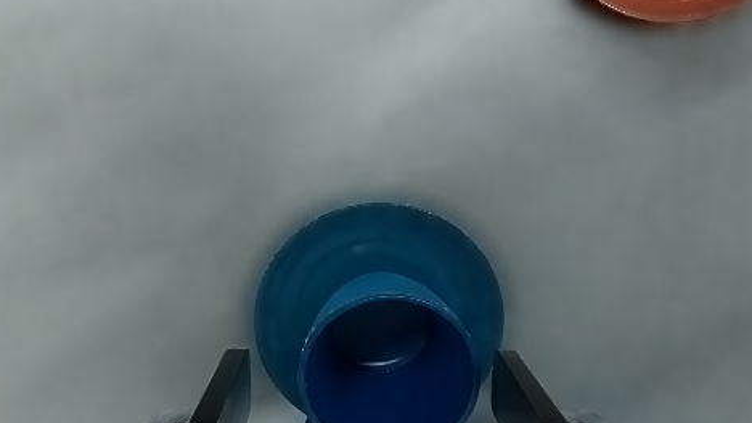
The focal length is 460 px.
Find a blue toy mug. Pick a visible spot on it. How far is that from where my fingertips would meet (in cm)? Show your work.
Where the fingertips would meet: pixel (368, 359), depth ≈ 15.7 cm
Blue toy mug: pixel (397, 378), depth ≈ 18.2 cm
Ahead = object depth − fingertip depth = 18.2 − 15.7 = 2.5 cm
Right of the fingertips ≈ 1.3 cm
Down from the fingertips ≈ 1.8 cm
Total distance = √(ahead² + right² + down²) = √(2.5² + 1.3² + 1.8²) = 3.3 cm
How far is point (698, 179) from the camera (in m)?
0.180
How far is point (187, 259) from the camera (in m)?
0.187
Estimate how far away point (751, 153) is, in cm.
17.8
